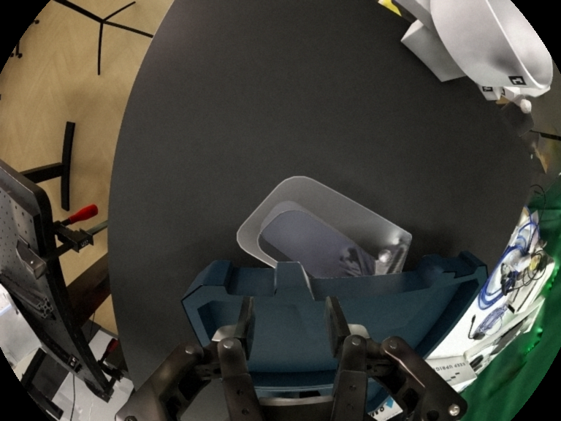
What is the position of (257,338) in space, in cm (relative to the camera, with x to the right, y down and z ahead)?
(-3.1, 17.3, 25.3)

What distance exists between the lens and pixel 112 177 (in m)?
0.218

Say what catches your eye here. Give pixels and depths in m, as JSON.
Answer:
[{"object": "blue cable coil", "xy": [484, 286], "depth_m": 0.312}]

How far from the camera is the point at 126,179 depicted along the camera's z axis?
220mm

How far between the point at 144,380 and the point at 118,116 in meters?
1.178

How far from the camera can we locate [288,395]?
0.331 metres

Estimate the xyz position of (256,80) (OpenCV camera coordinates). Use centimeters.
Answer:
(-2.5, -13.3, 19.1)

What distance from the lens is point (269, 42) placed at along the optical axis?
0.581ft

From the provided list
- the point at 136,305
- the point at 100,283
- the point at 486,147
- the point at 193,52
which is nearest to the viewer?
the point at 193,52

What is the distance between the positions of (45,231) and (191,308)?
0.254 m

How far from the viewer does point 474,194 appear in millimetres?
230

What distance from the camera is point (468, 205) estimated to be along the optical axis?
23.5cm

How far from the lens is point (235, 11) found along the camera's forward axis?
16.2 centimetres

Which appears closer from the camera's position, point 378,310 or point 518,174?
point 378,310

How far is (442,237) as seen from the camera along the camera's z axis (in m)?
0.250

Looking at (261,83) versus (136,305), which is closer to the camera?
(261,83)

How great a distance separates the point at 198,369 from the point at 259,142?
19.9 centimetres

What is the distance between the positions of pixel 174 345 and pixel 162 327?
0.051 m
